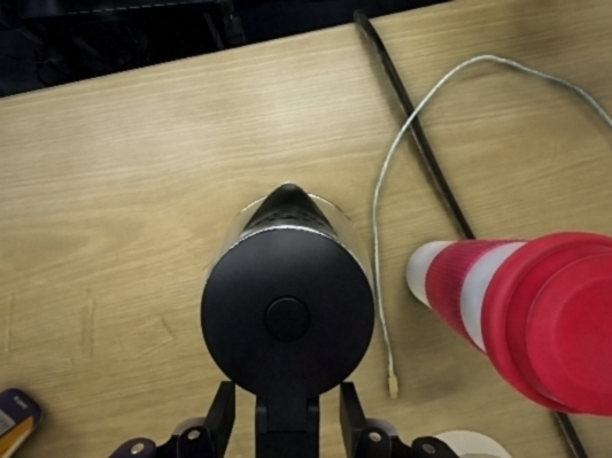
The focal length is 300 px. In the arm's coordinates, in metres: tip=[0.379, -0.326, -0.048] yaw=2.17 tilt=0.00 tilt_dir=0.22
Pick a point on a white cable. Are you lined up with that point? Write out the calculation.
White cable: at (393, 381)
Where the gripper would land: (287, 390)
Gap right in the picture ≈ 0.107 m
Gap up in the picture ≈ -0.074 m (measured parallel to the ground, though from here the point appears above the landing spot)
Picture right, in the arm's axes = (cos(yaw), sin(yaw)) = (cos(2.17), sin(2.17)) = (-0.564, 0.826)
Picture up, in the arm's axes = (-sin(yaw), cos(yaw)) = (-0.826, -0.564)
Move = gap right × picture right + gap up × picture up = 0.107 × (-0.564, 0.826) + (-0.074) × (-0.826, -0.564) = (0.001, 0.130) m
Target = tip + move = (0.379, -0.326) + (0.001, 0.130) = (0.380, -0.196) m
Distance to move = √(0.001² + 0.130²) = 0.130 m
Lined up (within 0.02 m)? 0.130 ≥ 0.02, so no
